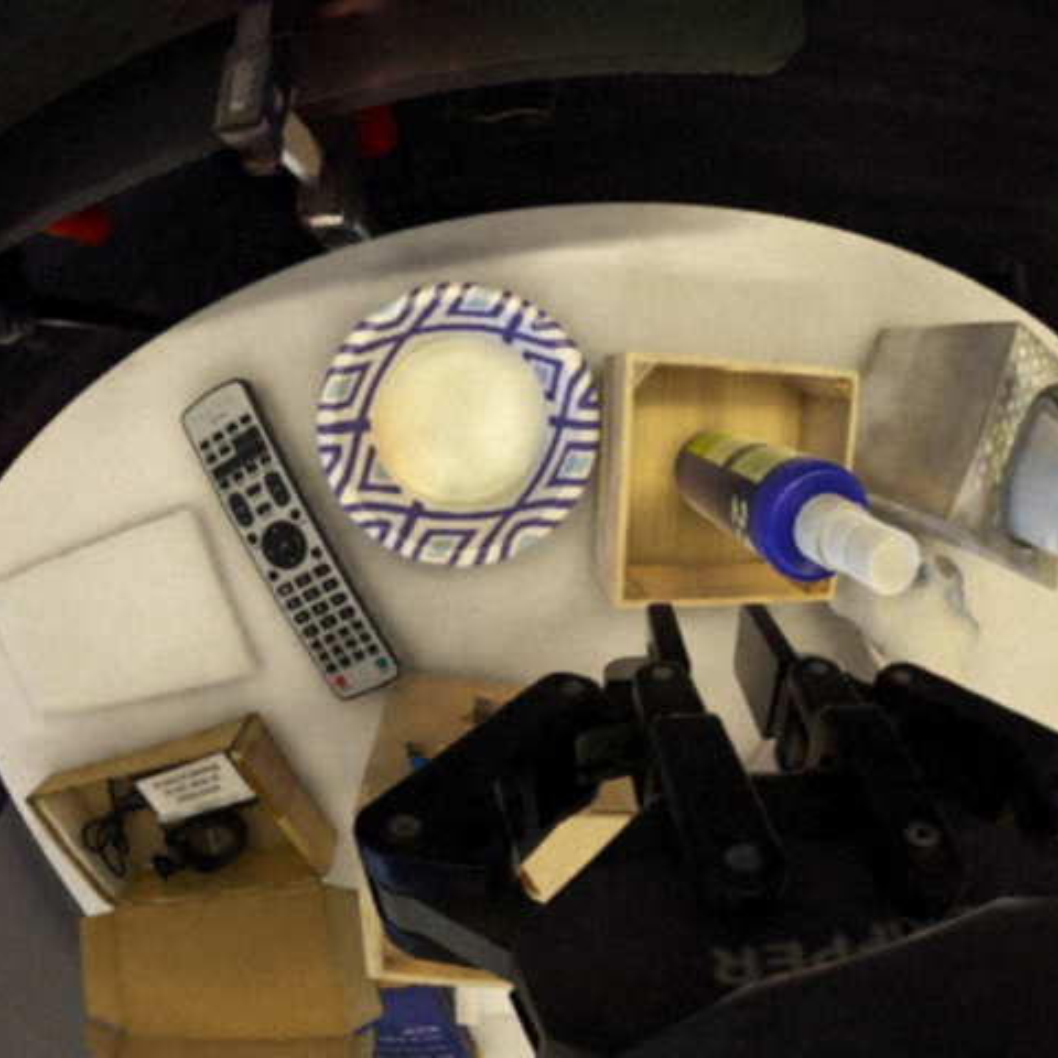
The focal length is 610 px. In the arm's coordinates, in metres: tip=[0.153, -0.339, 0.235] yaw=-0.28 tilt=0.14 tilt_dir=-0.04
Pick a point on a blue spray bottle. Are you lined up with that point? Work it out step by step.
Blue spray bottle: at (754, 477)
Going straight down, the gripper lands at: (594, 492)
Gap right in the picture ≈ 0.051 m
Gap up in the picture ≈ 0.029 m
Picture right, in the arm's axes = (cos(yaw), sin(yaw)) = (cos(-0.28), sin(-0.28)) = (0.961, -0.276)
Picture up, in the arm's axes = (-sin(yaw), cos(yaw)) = (0.276, 0.961)
Move = gap right × picture right + gap up × picture up = 0.051 × (0.961, -0.276) + 0.029 × (0.276, 0.961) = (0.057, 0.014) m
New position = tip + move = (0.153, -0.339) + (0.057, 0.014) = (0.210, -0.325) m
Distance to move = √(0.057² + 0.014²) = 0.059 m
Lined up (within 0.02 m)? 0.059 ≥ 0.02, so no
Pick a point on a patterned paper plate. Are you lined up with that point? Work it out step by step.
Patterned paper plate: at (441, 395)
Going straight down, the gripper lands at: (594, 492)
Gap right in the picture ≈ -0.090 m
Gap up in the picture ≈ 0.059 m
Picture right, in the arm's axes = (cos(yaw), sin(yaw)) = (cos(-0.28), sin(-0.28)) = (0.961, -0.276)
Picture up, in the arm's axes = (-sin(yaw), cos(yaw)) = (0.276, 0.961)
Move = gap right × picture right + gap up × picture up = -0.090 × (0.961, -0.276) + 0.059 × (0.276, 0.961) = (-0.070, 0.082) m
New position = tip + move = (0.153, -0.339) + (-0.070, 0.082) = (0.083, -0.257) m
Distance to move = √((-0.070)² + 0.082²) = 0.108 m
Lined up (within 0.02 m)? 0.108 ≥ 0.02, so no
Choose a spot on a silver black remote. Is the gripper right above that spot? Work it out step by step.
Silver black remote: at (247, 492)
Going straight down, the gripper lands at: (594, 492)
Gap right in the picture ≈ -0.204 m
Gap up in the picture ≈ 0.009 m
Picture right, in the arm's axes = (cos(yaw), sin(yaw)) = (cos(-0.28), sin(-0.28)) = (0.961, -0.276)
Picture up, in the arm's axes = (-sin(yaw), cos(yaw)) = (0.276, 0.961)
Move = gap right × picture right + gap up × picture up = -0.204 × (0.961, -0.276) + 0.009 × (0.276, 0.961) = (-0.194, 0.065) m
New position = tip + move = (0.153, -0.339) + (-0.194, 0.065) = (-0.041, -0.274) m
Distance to move = √((-0.194)² + 0.065²) = 0.205 m
Lined up (within 0.02 m)? 0.205 ≥ 0.02, so no
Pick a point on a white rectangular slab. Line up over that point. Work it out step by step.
White rectangular slab: at (76, 624)
Going straight down, the gripper lands at: (594, 492)
Gap right in the picture ≈ -0.375 m
Gap up in the picture ≈ -0.084 m
Picture right, in the arm's axes = (cos(yaw), sin(yaw)) = (cos(-0.28), sin(-0.28)) = (0.961, -0.276)
Picture up, in the arm's axes = (-sin(yaw), cos(yaw)) = (0.276, 0.961)
Move = gap right × picture right + gap up × picture up = -0.375 × (0.961, -0.276) + (-0.084) × (0.276, 0.961) = (-0.384, 0.023) m
New position = tip + move = (0.153, -0.339) + (-0.384, 0.023) = (-0.231, -0.316) m
Distance to move = √((-0.384)² + 0.023²) = 0.385 m
Lined up already (within 0.02 m)? 0.385 ≥ 0.02, so no
